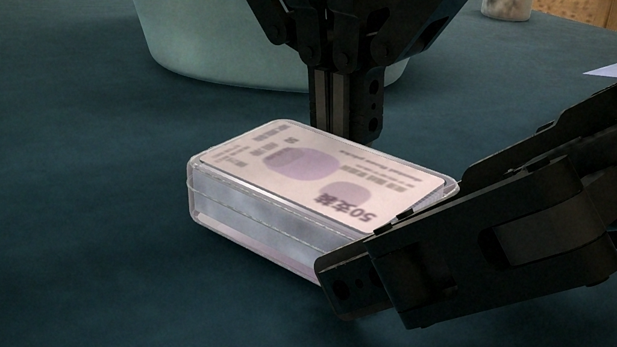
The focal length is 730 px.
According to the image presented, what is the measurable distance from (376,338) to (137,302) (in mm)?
77

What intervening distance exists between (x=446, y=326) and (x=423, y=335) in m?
0.010

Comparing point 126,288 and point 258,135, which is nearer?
point 126,288

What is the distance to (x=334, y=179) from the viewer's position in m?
0.261

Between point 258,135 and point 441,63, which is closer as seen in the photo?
point 258,135

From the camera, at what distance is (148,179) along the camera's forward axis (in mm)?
318

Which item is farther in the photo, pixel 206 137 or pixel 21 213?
pixel 206 137

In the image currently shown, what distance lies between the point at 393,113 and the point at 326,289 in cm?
22.4

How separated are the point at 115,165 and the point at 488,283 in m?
0.214

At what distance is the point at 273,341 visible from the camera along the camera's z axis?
0.221 metres

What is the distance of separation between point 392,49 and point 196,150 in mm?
128

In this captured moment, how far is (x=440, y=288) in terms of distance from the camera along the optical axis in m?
0.182

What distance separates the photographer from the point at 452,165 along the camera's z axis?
364 mm

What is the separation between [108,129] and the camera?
1.210 feet

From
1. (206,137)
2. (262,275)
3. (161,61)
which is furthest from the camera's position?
(161,61)

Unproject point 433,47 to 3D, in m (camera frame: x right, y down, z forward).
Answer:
(0.102, -0.103, 0.596)

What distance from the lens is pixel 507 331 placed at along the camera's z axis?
237mm

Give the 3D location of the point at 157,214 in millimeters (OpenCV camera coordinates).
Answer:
(-60, 16, 290)

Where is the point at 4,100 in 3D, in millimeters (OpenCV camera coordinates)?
(-165, -40, 394)

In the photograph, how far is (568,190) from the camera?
14.2 centimetres

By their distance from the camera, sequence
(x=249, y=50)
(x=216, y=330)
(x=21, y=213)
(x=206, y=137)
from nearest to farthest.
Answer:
1. (x=216, y=330)
2. (x=21, y=213)
3. (x=206, y=137)
4. (x=249, y=50)

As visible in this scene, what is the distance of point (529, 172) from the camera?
0.147m

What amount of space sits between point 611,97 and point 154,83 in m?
0.316
